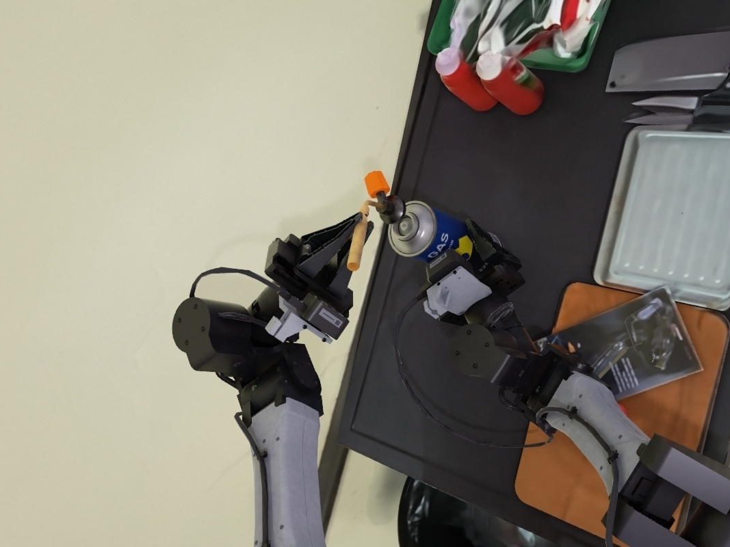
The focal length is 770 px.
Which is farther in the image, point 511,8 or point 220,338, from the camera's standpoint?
point 511,8

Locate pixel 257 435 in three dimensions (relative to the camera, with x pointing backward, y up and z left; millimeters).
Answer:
(-768, -162, 107)

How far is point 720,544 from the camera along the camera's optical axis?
0.611 metres

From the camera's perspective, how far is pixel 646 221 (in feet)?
3.021

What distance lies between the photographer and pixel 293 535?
0.673 meters

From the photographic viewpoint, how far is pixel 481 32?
971 mm

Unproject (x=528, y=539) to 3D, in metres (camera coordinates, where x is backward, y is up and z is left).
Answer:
(-1.418, -0.495, -0.304)

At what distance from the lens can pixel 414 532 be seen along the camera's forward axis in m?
1.351

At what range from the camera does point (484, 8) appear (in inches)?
39.53

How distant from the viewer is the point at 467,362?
82.7cm

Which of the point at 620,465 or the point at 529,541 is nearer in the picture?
the point at 620,465

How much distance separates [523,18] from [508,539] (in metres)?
0.957

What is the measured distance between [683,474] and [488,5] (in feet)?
2.127

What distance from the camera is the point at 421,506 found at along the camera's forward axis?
1.375m

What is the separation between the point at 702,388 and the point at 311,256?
458 millimetres

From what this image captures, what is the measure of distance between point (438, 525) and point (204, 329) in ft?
2.674

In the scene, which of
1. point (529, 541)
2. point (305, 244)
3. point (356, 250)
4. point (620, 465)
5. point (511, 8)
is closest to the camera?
point (620, 465)
